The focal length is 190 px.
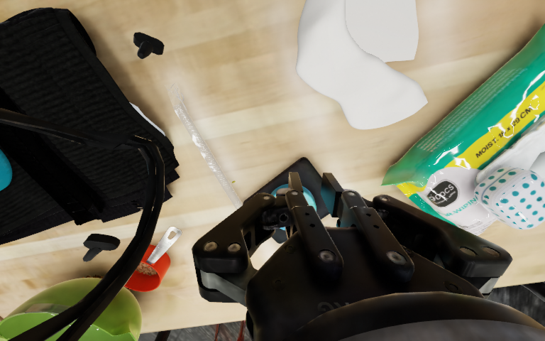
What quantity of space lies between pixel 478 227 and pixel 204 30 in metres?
0.41

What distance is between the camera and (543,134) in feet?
0.62

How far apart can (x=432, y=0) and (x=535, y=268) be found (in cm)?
49.8

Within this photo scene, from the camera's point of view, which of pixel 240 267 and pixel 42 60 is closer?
pixel 240 267

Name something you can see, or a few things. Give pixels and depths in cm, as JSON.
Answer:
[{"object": "crumpled white wipe", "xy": [344, 54], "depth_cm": 18.5}, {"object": "red measuring cup", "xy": [162, 264], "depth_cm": 32.2}, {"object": "clear plastic tube", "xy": [217, 170], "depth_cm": 26.3}, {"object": "polka-dot earbud case", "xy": [524, 203], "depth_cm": 18.1}]

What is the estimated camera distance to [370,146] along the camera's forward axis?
26.2 cm

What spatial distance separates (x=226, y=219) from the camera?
9.8 cm

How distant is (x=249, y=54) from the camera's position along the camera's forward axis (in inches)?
8.66

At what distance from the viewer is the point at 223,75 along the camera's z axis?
0.23m

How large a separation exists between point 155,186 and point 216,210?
195 mm

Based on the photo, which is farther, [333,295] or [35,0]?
[35,0]

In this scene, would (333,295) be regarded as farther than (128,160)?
No

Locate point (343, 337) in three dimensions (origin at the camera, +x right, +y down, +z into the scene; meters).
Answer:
(0.013, 0.030, 0.035)

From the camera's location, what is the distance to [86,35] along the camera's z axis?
8.16 inches

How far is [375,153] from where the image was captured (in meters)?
0.27

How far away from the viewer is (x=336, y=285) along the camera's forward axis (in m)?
0.07

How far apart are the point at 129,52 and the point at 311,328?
29.9cm

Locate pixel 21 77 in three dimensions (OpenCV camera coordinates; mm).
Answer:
(-254, -94, 195)
